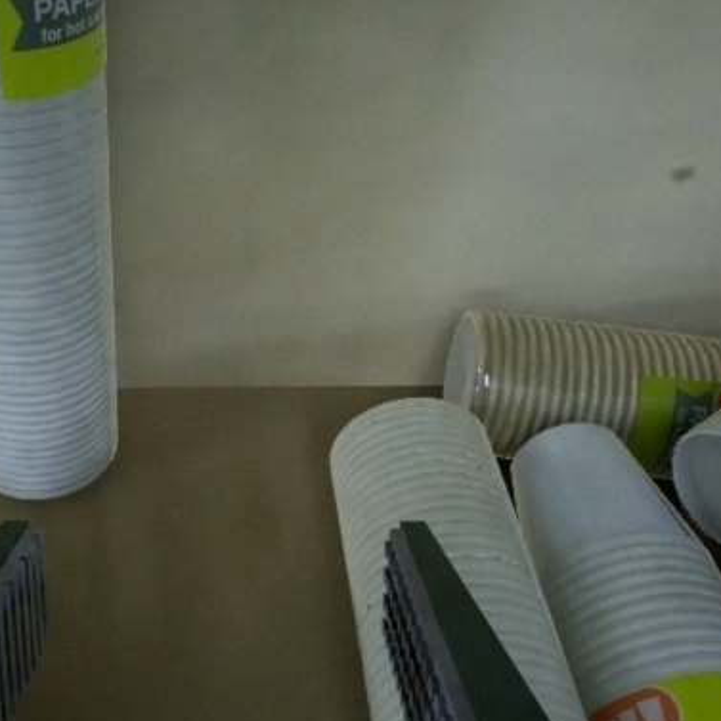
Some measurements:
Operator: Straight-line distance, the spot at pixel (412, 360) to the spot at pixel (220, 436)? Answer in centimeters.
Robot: They're about 8.3 centimeters apart.
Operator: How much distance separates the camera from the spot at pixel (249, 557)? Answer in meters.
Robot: The spot at pixel (249, 557) sits about 0.271 meters away.
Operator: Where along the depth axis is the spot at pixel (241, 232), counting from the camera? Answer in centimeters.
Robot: 28.6 centimeters.
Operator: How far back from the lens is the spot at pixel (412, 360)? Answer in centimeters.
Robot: I'd estimate 34.0 centimeters.
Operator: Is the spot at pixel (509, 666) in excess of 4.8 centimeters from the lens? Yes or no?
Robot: Yes.
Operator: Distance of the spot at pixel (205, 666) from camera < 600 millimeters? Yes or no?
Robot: Yes.
